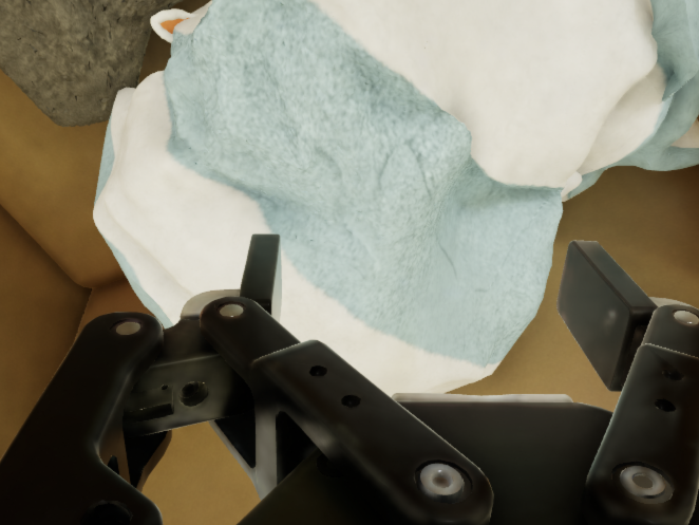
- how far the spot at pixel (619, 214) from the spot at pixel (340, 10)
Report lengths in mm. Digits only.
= 277
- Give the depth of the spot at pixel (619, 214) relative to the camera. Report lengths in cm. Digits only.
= 41.1
